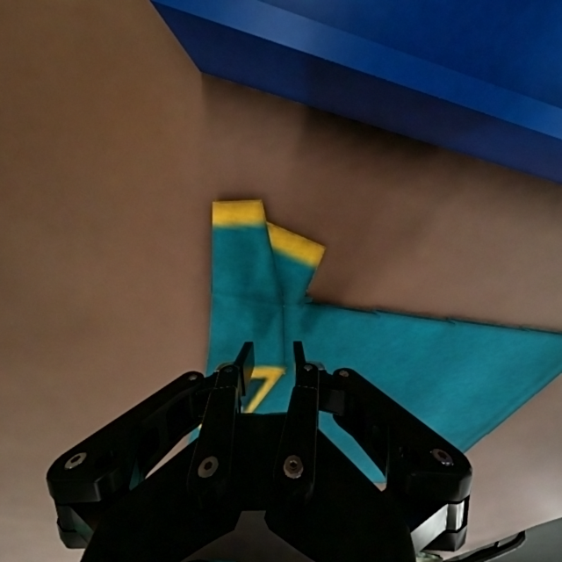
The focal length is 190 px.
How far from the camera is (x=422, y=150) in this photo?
0.381ft

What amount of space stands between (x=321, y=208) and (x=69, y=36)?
15.7cm

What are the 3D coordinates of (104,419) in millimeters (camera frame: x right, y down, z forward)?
(-222, 174, 241)

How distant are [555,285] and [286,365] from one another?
0.233 m

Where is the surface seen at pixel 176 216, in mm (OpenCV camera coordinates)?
(-73, -45, 134)

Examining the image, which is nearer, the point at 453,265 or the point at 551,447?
the point at 453,265

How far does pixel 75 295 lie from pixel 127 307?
42mm

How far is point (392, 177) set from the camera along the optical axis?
0.402 feet

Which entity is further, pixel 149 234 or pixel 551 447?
pixel 551 447

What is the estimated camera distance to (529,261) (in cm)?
14.6

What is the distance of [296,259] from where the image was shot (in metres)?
0.141

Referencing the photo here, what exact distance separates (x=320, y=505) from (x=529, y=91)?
8.10 inches

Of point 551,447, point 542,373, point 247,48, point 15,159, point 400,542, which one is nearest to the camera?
point 400,542

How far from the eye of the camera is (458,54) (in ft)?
0.312

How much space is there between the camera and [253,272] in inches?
5.58

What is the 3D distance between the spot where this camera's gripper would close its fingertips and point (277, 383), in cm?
6.3

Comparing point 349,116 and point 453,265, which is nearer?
point 349,116

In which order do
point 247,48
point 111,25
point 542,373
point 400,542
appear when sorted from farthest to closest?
point 542,373
point 111,25
point 247,48
point 400,542

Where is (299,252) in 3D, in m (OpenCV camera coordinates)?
(0.013, -0.021, 0.139)

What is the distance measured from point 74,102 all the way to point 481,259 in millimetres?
284

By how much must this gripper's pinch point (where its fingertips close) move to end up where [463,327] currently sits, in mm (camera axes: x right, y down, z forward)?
(165, -18, 8)

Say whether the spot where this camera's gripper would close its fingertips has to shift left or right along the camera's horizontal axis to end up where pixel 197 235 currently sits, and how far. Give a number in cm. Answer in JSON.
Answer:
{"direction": "left", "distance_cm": 5.5}

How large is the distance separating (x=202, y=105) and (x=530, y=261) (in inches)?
9.91

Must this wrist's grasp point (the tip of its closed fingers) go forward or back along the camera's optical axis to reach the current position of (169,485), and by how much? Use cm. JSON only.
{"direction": "back", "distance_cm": 10.1}

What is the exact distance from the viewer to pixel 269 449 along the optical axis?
0.221 ft

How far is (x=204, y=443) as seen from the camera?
0.064 m

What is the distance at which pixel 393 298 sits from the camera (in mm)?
161
